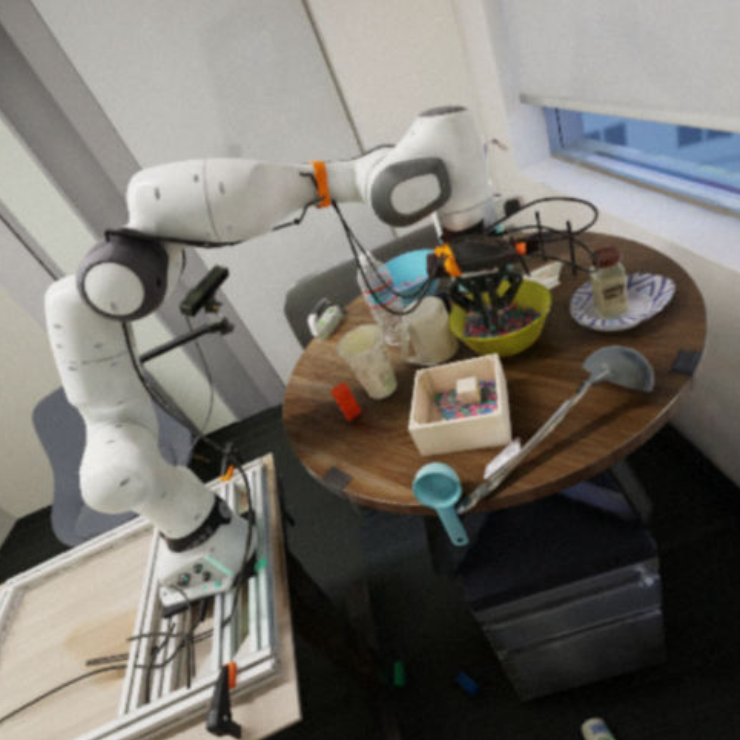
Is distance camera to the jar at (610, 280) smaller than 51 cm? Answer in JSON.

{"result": false}

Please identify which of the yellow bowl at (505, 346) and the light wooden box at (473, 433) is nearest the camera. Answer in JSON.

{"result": "light wooden box"}

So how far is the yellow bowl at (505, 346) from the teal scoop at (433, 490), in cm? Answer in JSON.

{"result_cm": 27.3}

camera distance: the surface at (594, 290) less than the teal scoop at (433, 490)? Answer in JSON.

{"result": false}

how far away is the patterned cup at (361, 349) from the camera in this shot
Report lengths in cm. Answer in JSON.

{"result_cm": 85.3}

